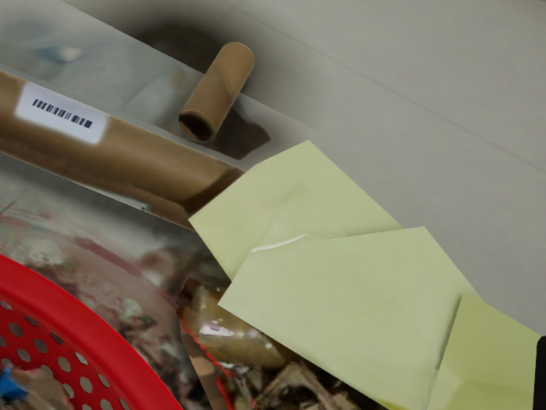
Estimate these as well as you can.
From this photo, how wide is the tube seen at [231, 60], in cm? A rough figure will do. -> 5 centimeters
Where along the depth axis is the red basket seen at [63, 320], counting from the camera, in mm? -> 342 millimeters
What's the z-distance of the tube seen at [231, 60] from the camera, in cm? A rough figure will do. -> 76 centimeters
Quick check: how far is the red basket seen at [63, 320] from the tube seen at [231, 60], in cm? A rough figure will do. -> 48 centimeters
